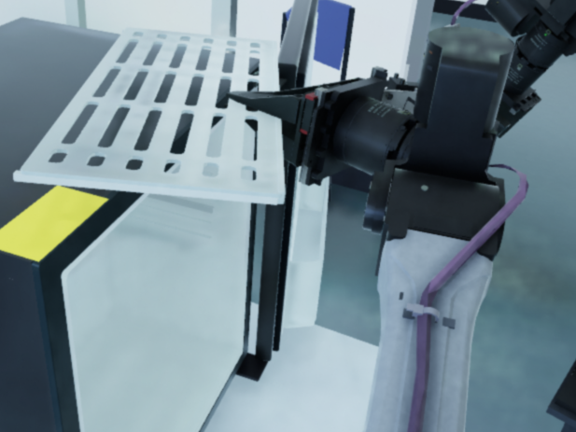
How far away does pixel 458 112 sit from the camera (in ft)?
1.42

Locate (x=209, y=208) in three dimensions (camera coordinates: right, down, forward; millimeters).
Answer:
(-102, -10, 858)

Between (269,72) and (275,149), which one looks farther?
(269,72)

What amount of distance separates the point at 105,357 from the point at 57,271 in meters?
0.54

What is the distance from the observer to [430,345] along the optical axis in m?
0.36

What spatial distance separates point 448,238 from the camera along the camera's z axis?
40.1 cm

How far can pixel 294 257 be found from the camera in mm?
1161

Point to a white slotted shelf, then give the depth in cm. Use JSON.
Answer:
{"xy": [107, 174], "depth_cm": 41.3}

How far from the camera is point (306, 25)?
932mm

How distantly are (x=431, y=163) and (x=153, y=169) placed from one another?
0.19 metres

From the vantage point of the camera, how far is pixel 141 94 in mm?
542

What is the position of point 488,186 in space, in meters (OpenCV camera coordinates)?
(0.128, -0.019, 0.432)

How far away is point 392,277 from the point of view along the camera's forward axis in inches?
15.28

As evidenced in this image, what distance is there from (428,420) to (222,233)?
0.57m

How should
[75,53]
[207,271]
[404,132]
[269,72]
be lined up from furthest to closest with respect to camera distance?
[207,271]
[75,53]
[269,72]
[404,132]

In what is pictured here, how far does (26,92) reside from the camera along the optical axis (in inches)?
25.24

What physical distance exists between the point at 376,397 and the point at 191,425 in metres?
0.58

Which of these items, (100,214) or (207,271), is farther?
(207,271)
